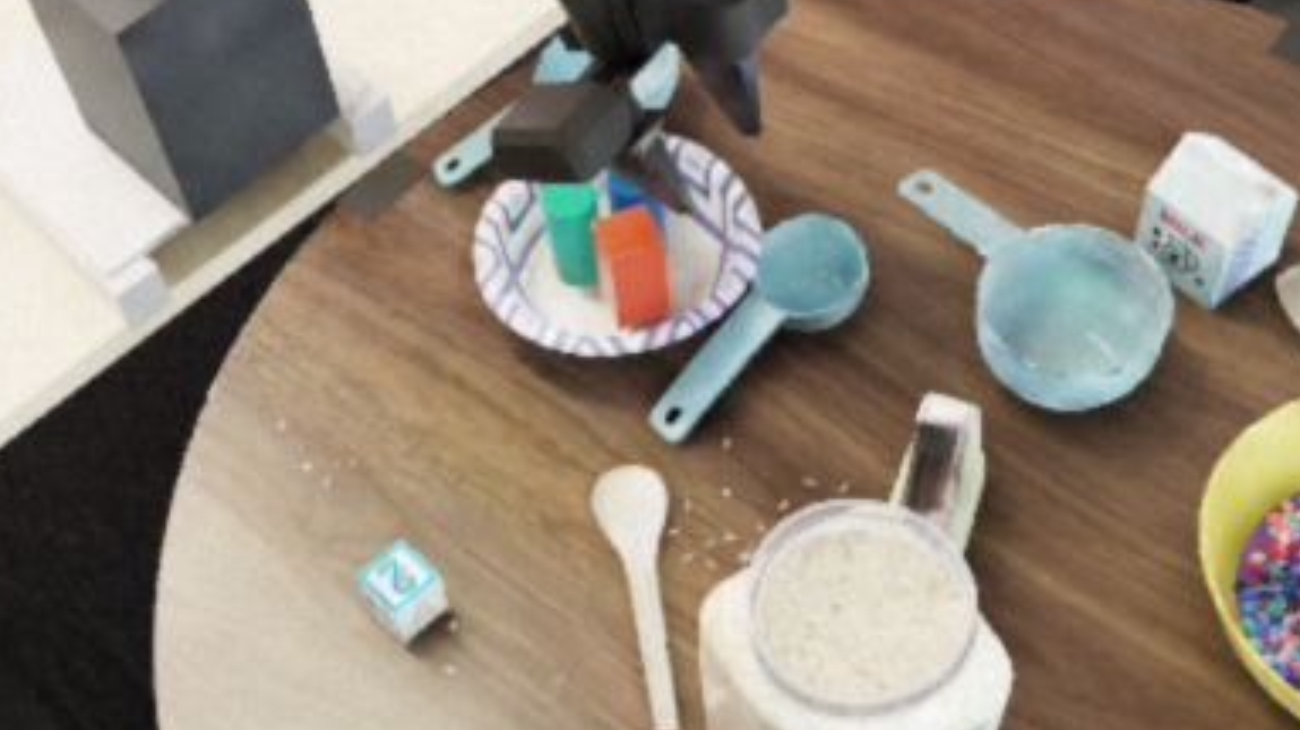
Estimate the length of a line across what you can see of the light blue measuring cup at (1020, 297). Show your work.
True size ≈ 7.9 cm
Opposite edges: (995, 373), (1044, 227)
Size in pixels = sqrt((1044 - 995)^2 + (373 - 227)^2) = 154 px
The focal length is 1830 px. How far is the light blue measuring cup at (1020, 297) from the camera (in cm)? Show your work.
Depth = focal length * true size / size in pixels = 1830 * 7.9 / 154 = 93.9 cm
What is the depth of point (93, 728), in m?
2.11
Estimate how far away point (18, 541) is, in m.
2.27
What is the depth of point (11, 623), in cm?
220.4
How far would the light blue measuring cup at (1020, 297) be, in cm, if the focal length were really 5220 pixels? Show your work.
Depth = focal length * true size / size in pixels = 5220 * 7.9 / 154 = 267.8 cm
